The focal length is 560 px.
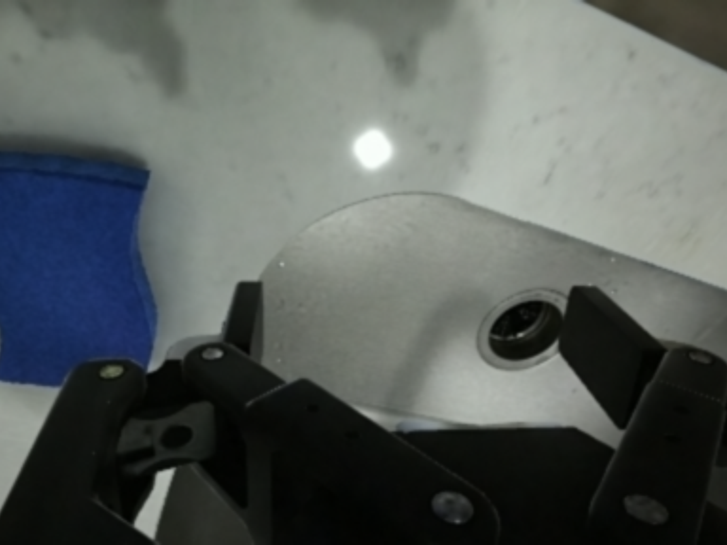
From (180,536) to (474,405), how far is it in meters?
0.39

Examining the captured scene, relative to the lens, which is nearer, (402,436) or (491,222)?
(402,436)

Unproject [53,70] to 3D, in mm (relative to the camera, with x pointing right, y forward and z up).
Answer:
(-122, 211, 79)

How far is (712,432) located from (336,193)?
193 millimetres

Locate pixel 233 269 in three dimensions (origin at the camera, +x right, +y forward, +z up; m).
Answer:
(-0.064, 0.273, 0.001)

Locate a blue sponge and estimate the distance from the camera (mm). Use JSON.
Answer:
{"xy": [38, 210], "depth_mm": 215}

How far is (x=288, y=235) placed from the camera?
268 millimetres

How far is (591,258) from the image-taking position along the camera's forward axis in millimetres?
620

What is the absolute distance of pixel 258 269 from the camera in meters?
0.28

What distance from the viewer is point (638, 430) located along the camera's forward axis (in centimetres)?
9.0

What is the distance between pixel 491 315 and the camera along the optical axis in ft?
2.13

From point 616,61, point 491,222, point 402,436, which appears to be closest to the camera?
point 402,436

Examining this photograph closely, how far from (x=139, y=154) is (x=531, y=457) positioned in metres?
0.20

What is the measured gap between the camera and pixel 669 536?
7.1 centimetres

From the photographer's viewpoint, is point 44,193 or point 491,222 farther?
point 491,222

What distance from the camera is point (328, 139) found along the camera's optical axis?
0.25 metres

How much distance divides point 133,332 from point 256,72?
5.07 inches

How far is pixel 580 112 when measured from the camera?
0.856 ft
